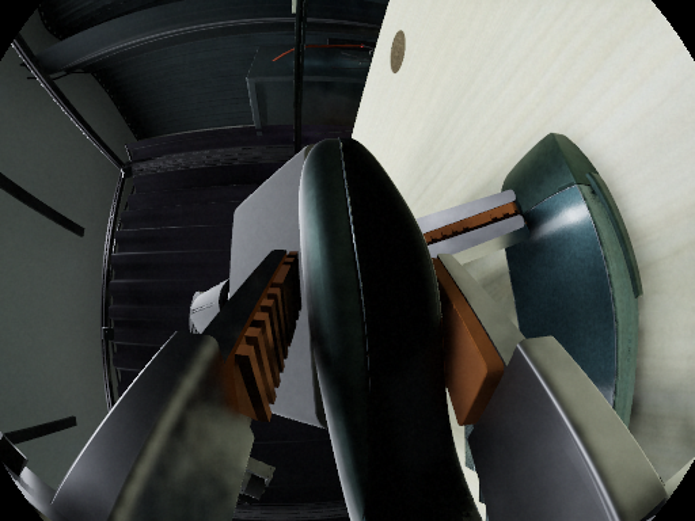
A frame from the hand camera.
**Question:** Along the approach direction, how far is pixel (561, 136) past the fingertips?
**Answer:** About 1in

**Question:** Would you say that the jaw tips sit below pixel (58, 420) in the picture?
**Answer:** No

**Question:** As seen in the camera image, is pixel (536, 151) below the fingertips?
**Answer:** No

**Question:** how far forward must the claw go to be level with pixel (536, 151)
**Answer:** About 1in

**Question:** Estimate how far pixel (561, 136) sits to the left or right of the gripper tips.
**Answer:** 3in to the right

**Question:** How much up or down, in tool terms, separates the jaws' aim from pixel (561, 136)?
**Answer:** 2in up

